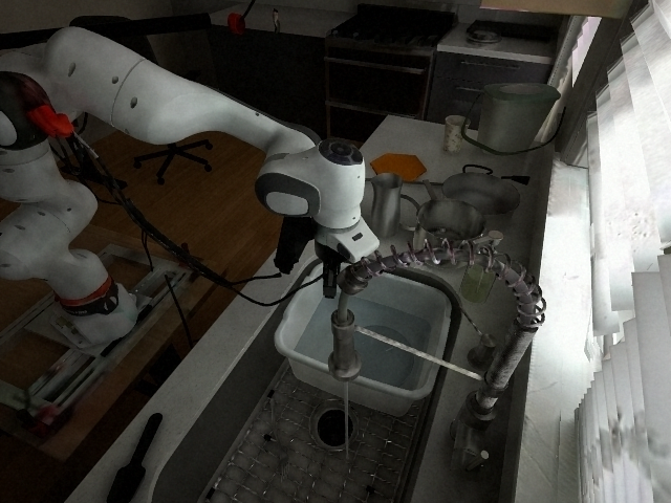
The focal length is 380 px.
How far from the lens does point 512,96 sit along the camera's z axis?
121.4 cm

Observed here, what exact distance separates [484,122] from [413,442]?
1.069m

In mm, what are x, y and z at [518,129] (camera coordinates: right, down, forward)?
(631, -421, 1296)

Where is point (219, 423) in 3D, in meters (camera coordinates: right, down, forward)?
(-0.244, 0.364, 0.792)

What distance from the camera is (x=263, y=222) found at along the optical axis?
2539 millimetres

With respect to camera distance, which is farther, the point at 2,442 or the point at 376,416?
the point at 2,442

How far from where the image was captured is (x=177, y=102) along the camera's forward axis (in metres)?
0.535

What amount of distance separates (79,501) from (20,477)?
1.248 metres

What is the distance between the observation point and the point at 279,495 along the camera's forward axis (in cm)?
80.9

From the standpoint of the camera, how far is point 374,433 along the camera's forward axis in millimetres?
902

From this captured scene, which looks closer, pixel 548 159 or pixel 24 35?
pixel 24 35

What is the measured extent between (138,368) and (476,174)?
3.610 feet

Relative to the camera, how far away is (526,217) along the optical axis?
1.109 metres

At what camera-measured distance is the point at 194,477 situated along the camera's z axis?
756mm

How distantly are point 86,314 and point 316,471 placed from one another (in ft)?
2.128

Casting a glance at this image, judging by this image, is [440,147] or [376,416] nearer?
[376,416]

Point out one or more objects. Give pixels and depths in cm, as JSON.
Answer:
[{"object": "metal sink grid", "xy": [370, 489], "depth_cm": 79.1}, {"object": "tap lever", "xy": [469, 471], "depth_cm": 55.8}, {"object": "orange trivet", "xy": [397, 165], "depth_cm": 131.5}, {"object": "faucet", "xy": [468, 419], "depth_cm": 59.2}, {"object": "metal pitcher", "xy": [388, 212], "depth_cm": 98.6}, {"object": "kitchen tap", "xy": [498, 370], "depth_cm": 49.6}]

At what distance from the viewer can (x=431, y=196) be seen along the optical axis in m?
1.021
